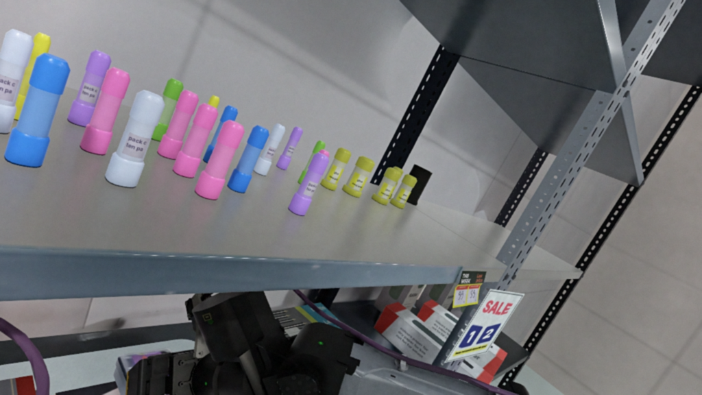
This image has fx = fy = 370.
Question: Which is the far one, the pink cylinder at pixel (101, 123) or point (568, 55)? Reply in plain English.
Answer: Between point (568, 55) and the pink cylinder at pixel (101, 123), the one that lies farther from the camera is point (568, 55).

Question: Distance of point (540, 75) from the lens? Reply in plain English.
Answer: The estimated depth of point (540, 75) from the camera is 756 mm.

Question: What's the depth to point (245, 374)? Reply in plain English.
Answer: Along the camera's viewing axis, point (245, 374) is 382 mm out.

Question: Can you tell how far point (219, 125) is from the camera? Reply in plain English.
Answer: From where the picture was taken, point (219, 125) is about 422 mm away.

